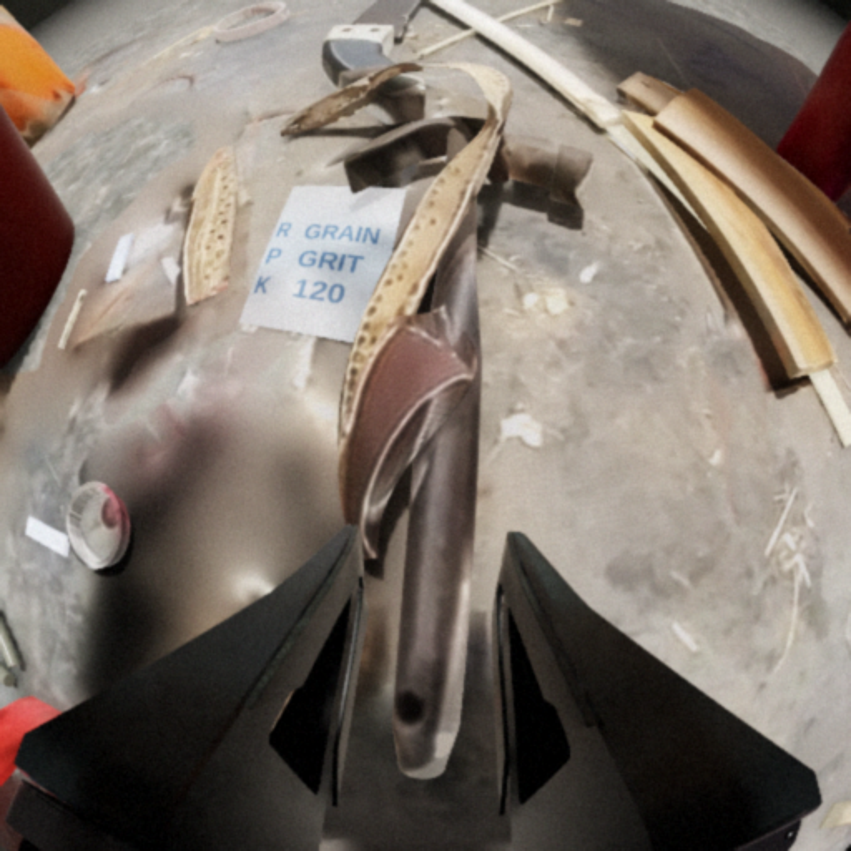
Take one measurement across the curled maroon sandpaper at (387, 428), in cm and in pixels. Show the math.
Physical size ~ 8.0 cm
Opposite edges: (342, 514), (443, 325)
Size in pixels = sqrt((443 - 342)**2 + (514 - 325)**2) = 214 px
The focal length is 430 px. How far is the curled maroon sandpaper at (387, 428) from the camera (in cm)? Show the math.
Depth = focal length * physical size / size in pixels = 430 * 8.0 / 214 = 16.1 cm
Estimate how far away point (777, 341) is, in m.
0.17
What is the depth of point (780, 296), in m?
0.17
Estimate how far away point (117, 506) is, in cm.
16.4
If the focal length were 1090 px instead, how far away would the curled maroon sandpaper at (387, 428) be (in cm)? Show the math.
Depth = focal length * physical size / size in pixels = 1090 * 8.0 / 214 = 40.7 cm
